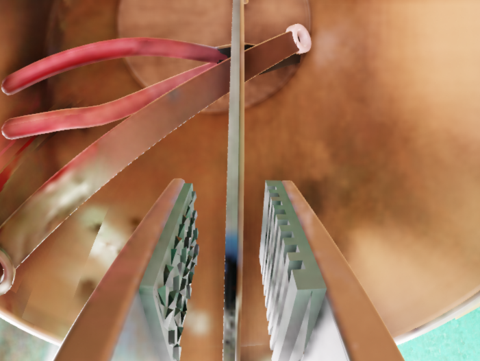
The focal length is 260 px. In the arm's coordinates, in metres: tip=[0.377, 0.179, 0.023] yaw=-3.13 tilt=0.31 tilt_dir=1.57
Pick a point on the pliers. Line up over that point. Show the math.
Pliers: at (152, 46)
Spot straight below the gripper: (231, 212)
Offset right in the image ≈ -0.030 m
Offset up in the image ≈ 0.037 m
Image right, in the arm's axes = (cos(yaw), sin(yaw)) = (cos(-3.13), sin(-3.13)) = (-1.000, -0.012)
Image up, in the arm's axes = (-sin(yaw), cos(yaw)) = (0.012, -1.000)
Move = offset right × image right + offset up × image up = -0.030 × (-1.000, -0.012) + 0.037 × (0.012, -1.000) = (0.030, -0.037) m
Target = tip + move = (0.377, 0.179) + (0.030, -0.037) = (0.407, 0.142) m
Distance to move = √(0.030² + (-0.037)²) = 0.048 m
Lined up to begin with (within 0.02 m)? 0.048 ≥ 0.02, so no
